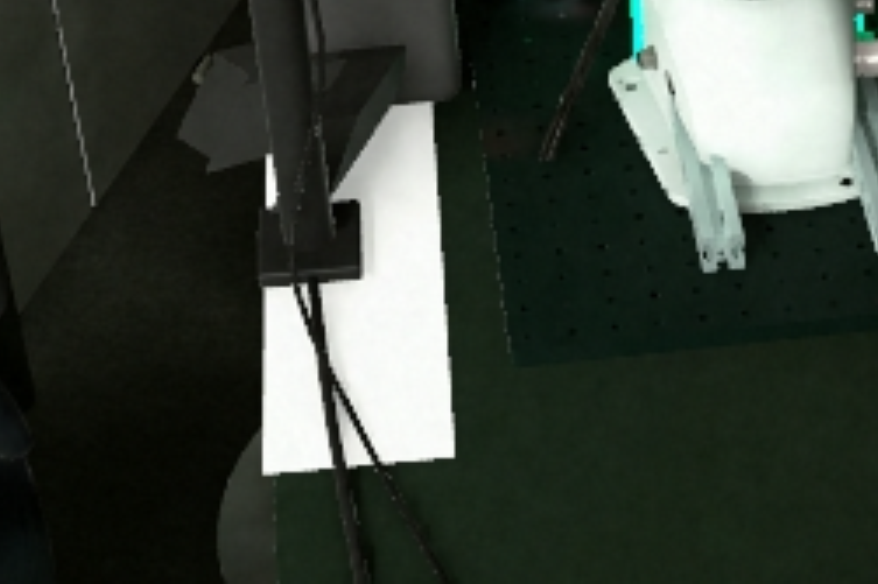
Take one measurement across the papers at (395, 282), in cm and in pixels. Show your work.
Physical size ≈ 7.5 cm
Edges: (322, 287), (444, 280)
Size in the image = sqrt((444 - 322)^2 + (287 - 280)^2) = 122 px
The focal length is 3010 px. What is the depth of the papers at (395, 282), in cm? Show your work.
Distance from the camera = focal length * physical size / size in the image = 3010 * 7.5 / 122 = 185.0 cm
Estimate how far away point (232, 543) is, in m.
3.13
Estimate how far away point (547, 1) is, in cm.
204.6
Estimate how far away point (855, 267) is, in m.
1.78
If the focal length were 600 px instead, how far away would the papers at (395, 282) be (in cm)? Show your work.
Distance from the camera = focal length * physical size / size in the image = 600 * 7.5 / 122 = 36.9 cm
